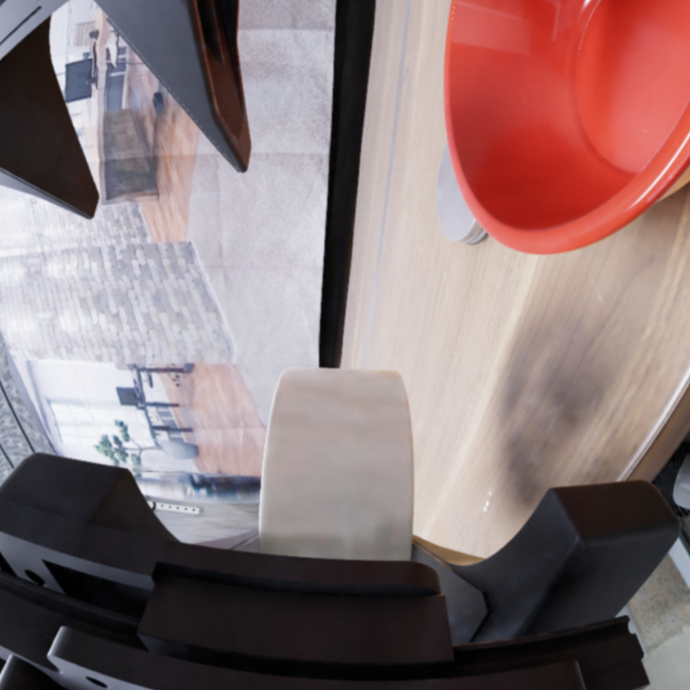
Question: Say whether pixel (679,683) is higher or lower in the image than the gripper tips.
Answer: In the image, pixel (679,683) appears lower than the gripper tips.

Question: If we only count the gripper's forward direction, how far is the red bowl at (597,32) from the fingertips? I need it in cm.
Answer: The red bowl at (597,32): 6.2 cm.

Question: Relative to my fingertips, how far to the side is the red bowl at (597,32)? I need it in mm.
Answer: 110 mm right to line up with the red bowl at (597,32).

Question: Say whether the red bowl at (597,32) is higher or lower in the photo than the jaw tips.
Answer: The red bowl at (597,32) is higher in the photo.

